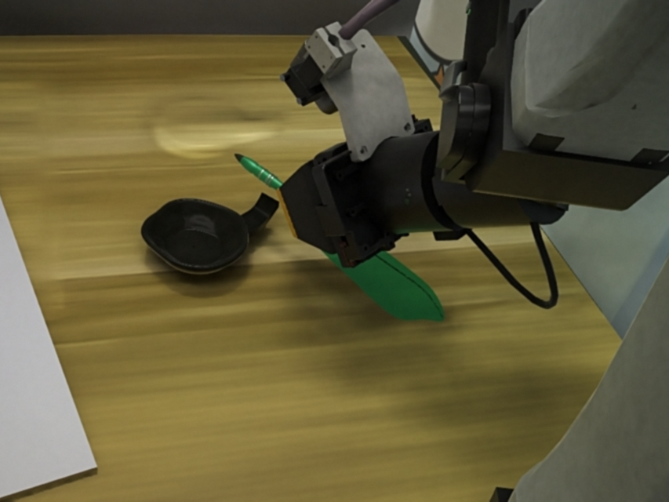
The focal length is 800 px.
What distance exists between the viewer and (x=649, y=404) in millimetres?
184

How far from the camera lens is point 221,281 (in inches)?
21.51

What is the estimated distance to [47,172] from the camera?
616mm

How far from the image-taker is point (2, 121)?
66.2cm

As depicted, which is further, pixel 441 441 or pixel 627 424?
pixel 441 441

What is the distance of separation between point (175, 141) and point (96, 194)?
0.321 feet

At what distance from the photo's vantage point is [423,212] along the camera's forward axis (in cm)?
43.8

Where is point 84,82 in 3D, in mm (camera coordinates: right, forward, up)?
(-229, 728, 154)

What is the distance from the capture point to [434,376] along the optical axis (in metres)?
0.506

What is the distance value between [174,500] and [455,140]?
0.233 meters

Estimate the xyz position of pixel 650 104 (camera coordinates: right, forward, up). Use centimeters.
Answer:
(10.5, 27.0, 4.9)

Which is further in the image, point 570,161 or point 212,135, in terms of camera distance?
point 212,135

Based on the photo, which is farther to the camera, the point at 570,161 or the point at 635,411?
the point at 570,161

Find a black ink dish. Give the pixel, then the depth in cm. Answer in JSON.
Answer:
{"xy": [179, 222], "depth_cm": 57.6}

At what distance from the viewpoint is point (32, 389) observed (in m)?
0.451

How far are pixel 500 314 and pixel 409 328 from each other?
70mm

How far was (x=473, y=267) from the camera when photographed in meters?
0.596

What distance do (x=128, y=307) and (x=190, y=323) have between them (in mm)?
42
